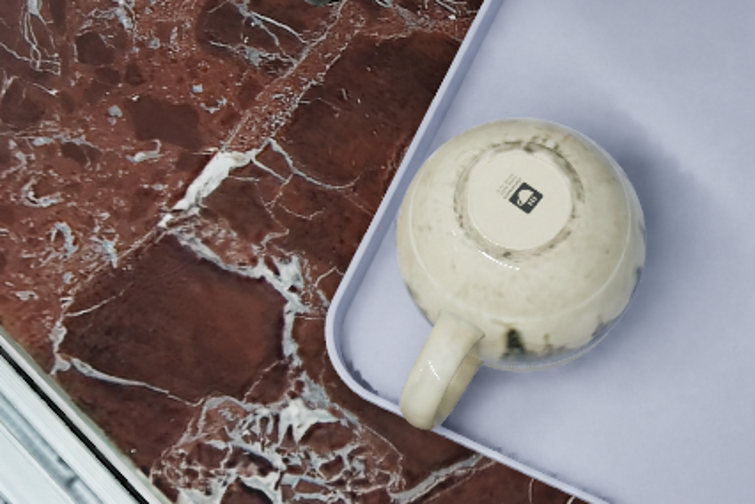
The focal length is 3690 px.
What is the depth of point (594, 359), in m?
1.57
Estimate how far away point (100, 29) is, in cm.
165.5
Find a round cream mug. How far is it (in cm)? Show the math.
Pixel: (569, 242)
Opposite edges: (518, 117), (524, 372)
Apparent size = sqrt((524 - 518)**2 + (372 - 117)**2) = 255 px
True size ~ 10.6 cm
Distance = focal length * true size / apparent size = 3690 * 10.6 / 255 = 153.4 cm
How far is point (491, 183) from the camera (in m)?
1.51
